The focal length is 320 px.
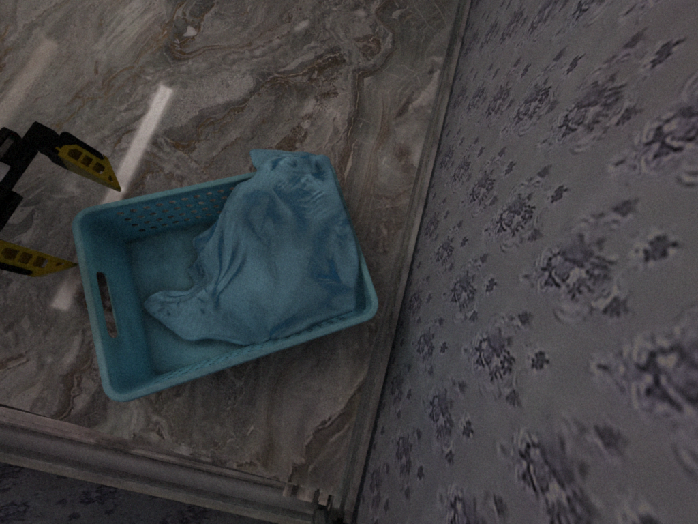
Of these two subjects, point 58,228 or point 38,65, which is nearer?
point 58,228

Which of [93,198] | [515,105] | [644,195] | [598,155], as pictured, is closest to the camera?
[644,195]

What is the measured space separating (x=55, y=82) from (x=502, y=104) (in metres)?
0.605

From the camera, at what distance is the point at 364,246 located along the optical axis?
1.579ft

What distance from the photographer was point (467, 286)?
313 millimetres

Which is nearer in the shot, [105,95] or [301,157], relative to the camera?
[301,157]

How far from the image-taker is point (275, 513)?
43.3cm

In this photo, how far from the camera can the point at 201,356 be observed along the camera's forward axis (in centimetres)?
41.1

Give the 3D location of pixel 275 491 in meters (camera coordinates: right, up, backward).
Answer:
(-0.101, -0.314, -0.437)

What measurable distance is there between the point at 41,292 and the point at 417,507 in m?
0.495

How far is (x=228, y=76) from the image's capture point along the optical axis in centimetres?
50.3

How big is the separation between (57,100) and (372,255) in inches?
19.66

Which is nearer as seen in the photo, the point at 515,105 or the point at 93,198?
the point at 515,105

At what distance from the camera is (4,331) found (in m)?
0.386

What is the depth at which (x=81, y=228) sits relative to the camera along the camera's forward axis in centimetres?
34.3

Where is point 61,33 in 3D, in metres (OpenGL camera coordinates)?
(-0.427, 0.339, -0.473)

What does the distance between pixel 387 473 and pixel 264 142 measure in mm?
475

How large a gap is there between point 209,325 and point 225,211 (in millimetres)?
146

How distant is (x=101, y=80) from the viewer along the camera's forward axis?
46.8 cm

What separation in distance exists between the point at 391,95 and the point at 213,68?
0.290 metres

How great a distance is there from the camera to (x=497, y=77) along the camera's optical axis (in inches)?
15.53

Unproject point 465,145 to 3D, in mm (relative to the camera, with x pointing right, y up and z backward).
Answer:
(158, 158, -433)

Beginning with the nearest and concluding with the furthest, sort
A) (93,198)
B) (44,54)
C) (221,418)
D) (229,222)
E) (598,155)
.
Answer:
(598,155) < (229,222) < (221,418) < (93,198) < (44,54)
